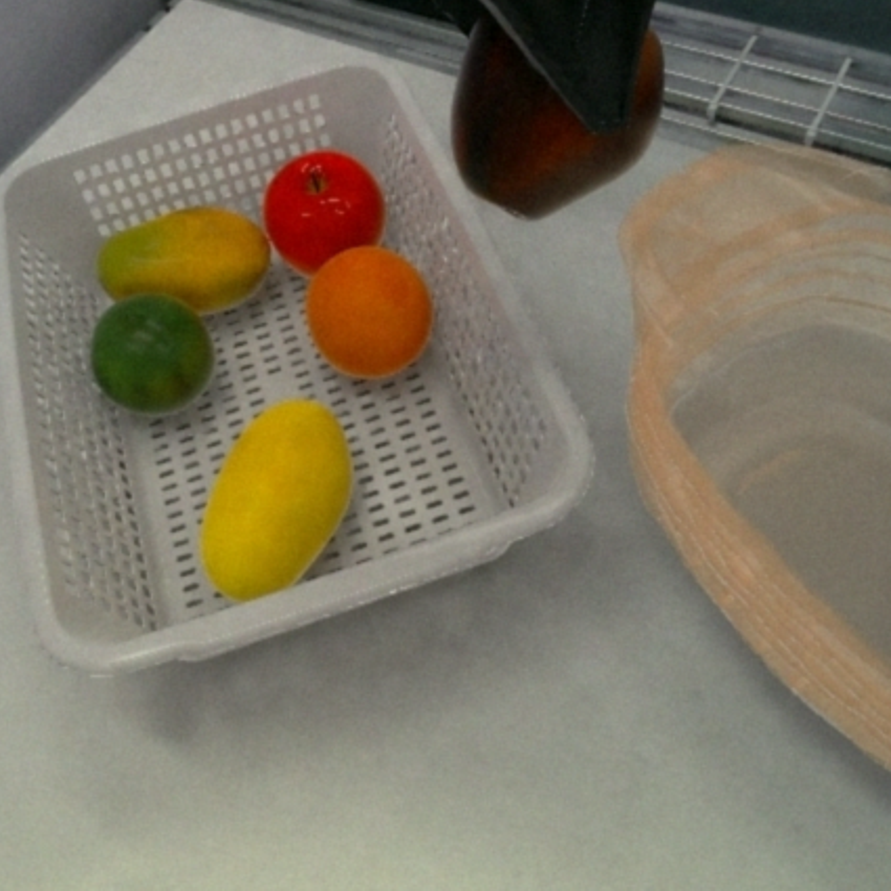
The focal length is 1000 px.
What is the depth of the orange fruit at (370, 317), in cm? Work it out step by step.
Real span ≈ 7.6 cm
Edge pixels: (370, 247), (370, 378)
Apparent span = 378 - 247 = 131 px
Depth = focal length · real span / apparent span = 1000 · 7.6 / 131 = 58.0 cm
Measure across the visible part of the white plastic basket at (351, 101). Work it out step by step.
Real span ≈ 27.1 cm
Edge pixels: (6, 444), (510, 270)
Apparent span = √((510 - 6)² + (444 - 270)²) = 533 px
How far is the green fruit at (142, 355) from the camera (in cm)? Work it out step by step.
Real span ≈ 7.2 cm
Edge pixels: (90, 355), (215, 355)
Apparent span = 215 - 90 = 125 px
Depth = focal length · real span / apparent span = 1000 · 7.2 / 125 = 57.6 cm
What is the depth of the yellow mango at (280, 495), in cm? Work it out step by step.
Real span ≈ 11.5 cm
Edge pixels: (229, 599), (325, 406)
Apparent span = √((325 - 229)² + (599 - 406)²) = 216 px
Depth = focal length · real span / apparent span = 1000 · 11.5 / 216 = 53.2 cm
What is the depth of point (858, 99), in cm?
69.6
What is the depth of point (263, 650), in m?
0.535
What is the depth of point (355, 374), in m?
0.588
